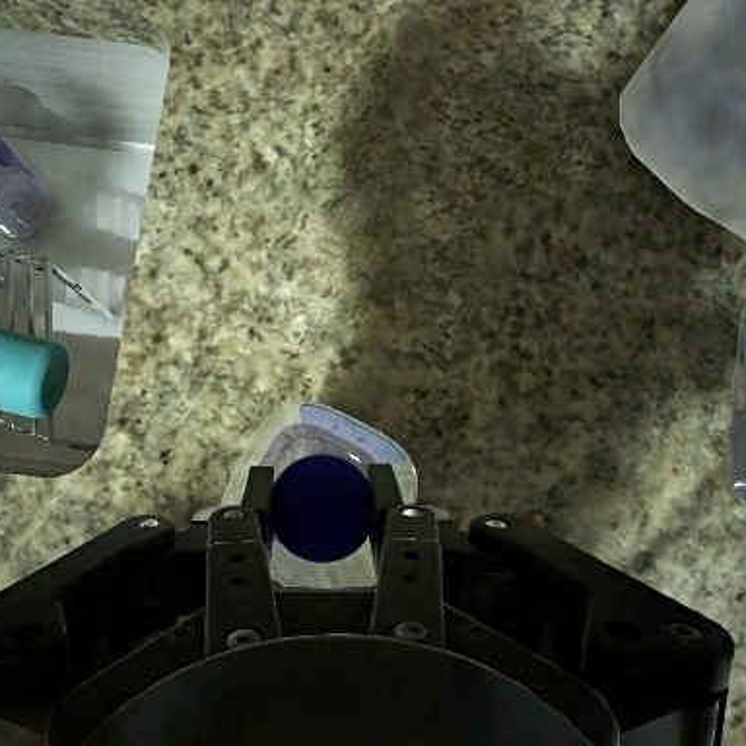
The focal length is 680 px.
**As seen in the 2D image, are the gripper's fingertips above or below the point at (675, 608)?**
above

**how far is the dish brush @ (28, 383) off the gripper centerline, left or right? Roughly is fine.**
left by 18 centimeters

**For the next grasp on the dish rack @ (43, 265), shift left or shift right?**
left

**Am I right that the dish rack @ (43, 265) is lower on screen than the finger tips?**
no

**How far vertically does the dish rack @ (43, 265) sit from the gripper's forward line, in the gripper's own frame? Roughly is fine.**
up by 6 centimeters

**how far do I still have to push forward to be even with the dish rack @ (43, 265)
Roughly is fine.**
29 centimeters

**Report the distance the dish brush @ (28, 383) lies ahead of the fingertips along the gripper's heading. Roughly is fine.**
21 centimeters

